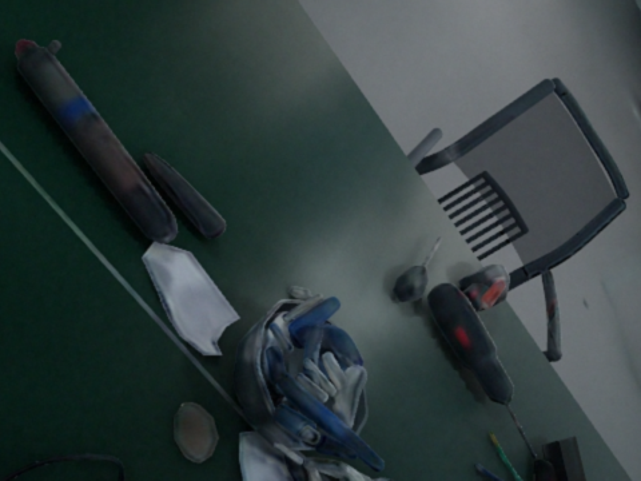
Between the brown disc near [192, 424] and pixel [548, 429], the one that comes first in depth is the brown disc near [192, 424].
Between pixel [550, 390] and the white paper slip near [212, 310], the one that comes first in depth is the white paper slip near [212, 310].
Between pixel [586, 440] and pixel [266, 94], the one that comes first in depth is pixel [266, 94].
The range from the camera to pixel [406, 370] is 0.936m.
Measured point to point, the brown disc near [192, 424] and the white paper slip near [212, 310] are 0.112m apart.
The vector from pixel [266, 94] to pixel [275, 4] has a length of 0.176m.
Pixel [383, 209] lies at roughly 1.053m from the camera.
